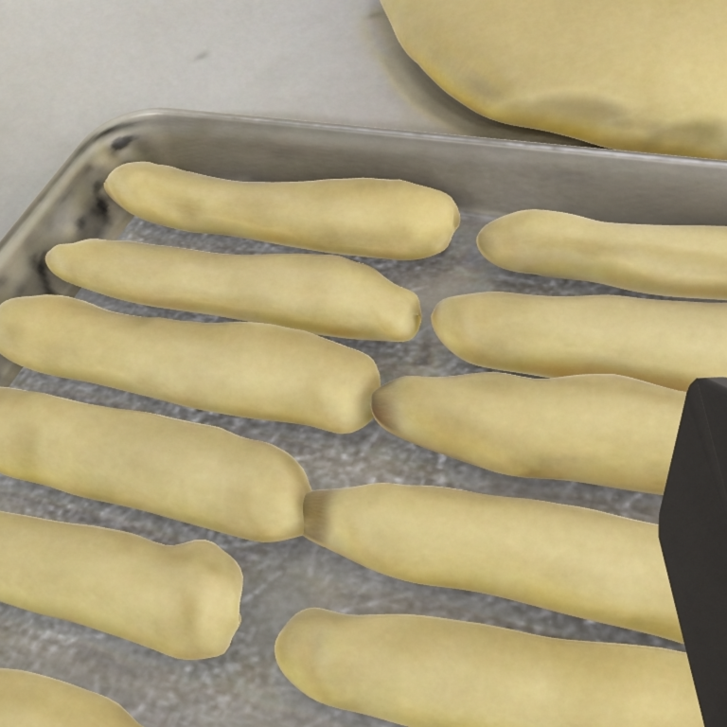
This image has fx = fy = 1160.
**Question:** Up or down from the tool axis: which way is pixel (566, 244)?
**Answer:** down

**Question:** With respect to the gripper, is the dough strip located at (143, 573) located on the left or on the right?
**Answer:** left

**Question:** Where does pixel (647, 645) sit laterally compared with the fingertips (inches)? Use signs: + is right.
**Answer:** +4.3

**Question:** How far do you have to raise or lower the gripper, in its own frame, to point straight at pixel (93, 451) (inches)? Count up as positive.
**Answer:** -5.9

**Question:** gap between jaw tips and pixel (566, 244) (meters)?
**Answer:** 0.322

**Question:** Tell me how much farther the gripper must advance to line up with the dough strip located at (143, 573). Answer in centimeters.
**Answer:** 16.7

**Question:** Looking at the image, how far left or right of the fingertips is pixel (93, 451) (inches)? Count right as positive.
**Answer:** -1.7

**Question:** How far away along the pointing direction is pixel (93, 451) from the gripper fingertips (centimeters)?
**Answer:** 21.5

